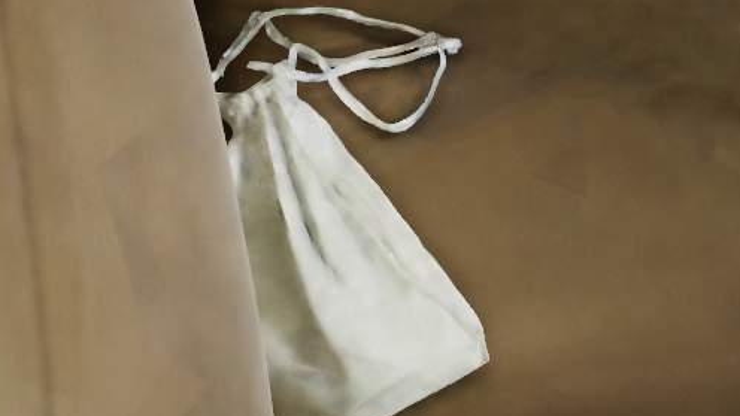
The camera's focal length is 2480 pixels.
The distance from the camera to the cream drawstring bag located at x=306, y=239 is 156cm.
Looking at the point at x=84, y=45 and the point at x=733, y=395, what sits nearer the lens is the point at x=84, y=45.
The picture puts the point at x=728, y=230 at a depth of 158cm.
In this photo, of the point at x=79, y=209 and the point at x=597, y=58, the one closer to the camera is the point at x=79, y=209.
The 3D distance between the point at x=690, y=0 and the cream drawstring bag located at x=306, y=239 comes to 32cm.
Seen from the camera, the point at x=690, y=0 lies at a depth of 167cm.
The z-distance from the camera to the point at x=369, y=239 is 155cm.
